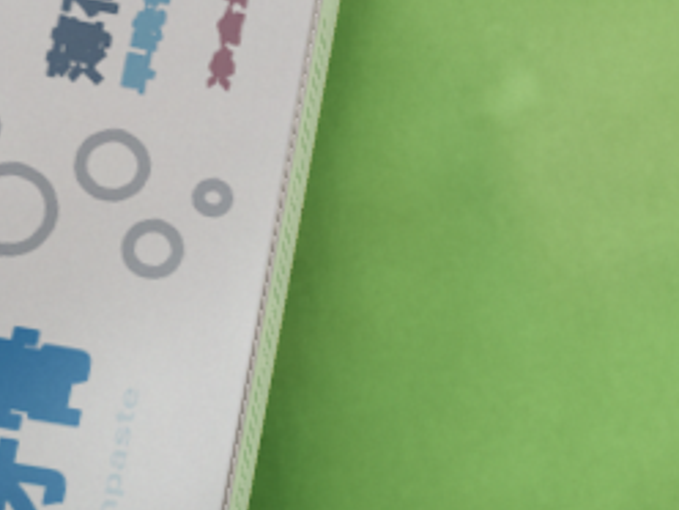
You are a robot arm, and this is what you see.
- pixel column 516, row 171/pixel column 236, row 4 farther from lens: Pixel column 516, row 171.
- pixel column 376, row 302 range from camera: 176 mm.
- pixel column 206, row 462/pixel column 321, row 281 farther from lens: Pixel column 321, row 281.
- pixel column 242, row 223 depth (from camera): 138 mm.
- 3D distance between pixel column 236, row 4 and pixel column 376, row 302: 61 mm.
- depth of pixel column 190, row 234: 137 mm.
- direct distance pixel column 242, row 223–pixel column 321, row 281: 42 mm.
